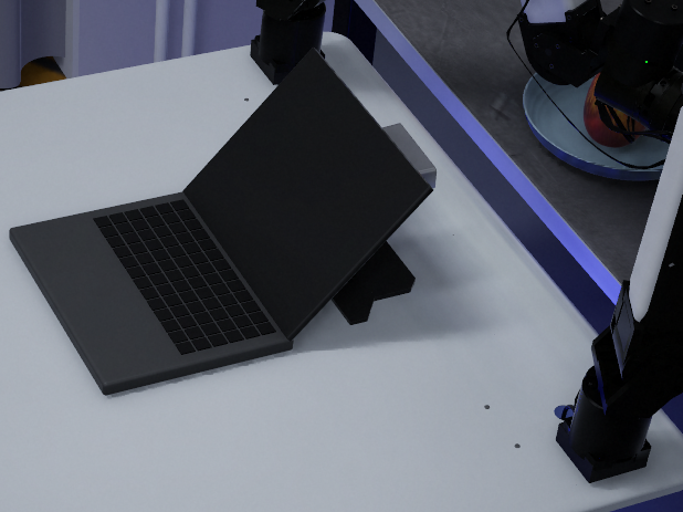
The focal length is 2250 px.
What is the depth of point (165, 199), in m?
2.030
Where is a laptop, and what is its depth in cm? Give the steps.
Position in the image: (168, 252)
Opposite edges: (68, 338), (394, 143)
Apparent span = sqrt((394 - 68)^2 + (338 - 143)^2) = 380 px
Real span ≈ 32.0 cm
Depth = focal length * real span / apparent span = 2250 * 32.0 / 380 = 189.5 cm
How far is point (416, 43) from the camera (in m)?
2.289
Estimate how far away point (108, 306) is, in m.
1.909
